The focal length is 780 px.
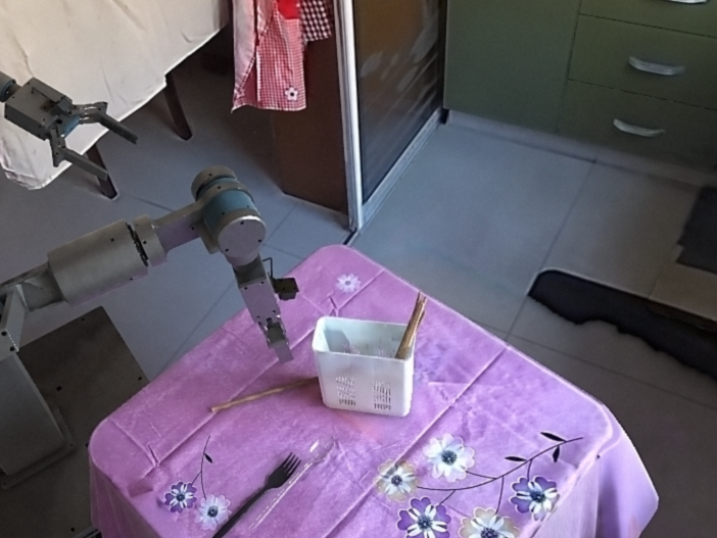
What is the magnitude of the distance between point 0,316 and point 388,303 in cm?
76.2

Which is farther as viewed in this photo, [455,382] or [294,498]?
[455,382]

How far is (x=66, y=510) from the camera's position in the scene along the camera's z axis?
5.288ft

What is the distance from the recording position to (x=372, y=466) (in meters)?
1.21

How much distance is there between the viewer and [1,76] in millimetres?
1286

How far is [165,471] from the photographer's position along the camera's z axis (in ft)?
3.99

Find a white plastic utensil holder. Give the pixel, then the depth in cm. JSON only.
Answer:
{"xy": [391, 374], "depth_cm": 117.5}

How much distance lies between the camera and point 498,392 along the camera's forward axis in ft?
4.22

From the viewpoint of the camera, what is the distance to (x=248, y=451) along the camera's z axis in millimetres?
1233

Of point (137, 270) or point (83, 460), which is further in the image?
point (83, 460)

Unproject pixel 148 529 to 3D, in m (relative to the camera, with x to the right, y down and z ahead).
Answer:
(-0.320, 0.397, 1.178)

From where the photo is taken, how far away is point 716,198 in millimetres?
2621

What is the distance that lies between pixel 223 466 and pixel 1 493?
0.73 metres

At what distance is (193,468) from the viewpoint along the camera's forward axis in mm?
1217

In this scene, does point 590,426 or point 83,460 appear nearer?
point 590,426

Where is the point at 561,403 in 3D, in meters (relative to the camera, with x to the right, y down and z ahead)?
(0.312, 0.210, 1.270)

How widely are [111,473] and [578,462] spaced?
0.71 m

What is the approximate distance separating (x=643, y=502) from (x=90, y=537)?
1074 mm
